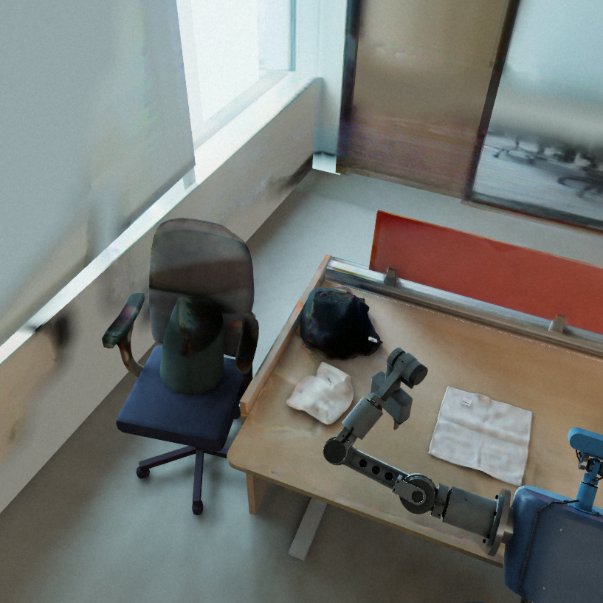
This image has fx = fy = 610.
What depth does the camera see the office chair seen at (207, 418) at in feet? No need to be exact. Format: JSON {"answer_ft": 8}
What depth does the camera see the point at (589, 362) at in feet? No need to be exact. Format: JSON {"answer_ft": 8}
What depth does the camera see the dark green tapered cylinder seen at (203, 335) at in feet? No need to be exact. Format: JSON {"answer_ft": 7}
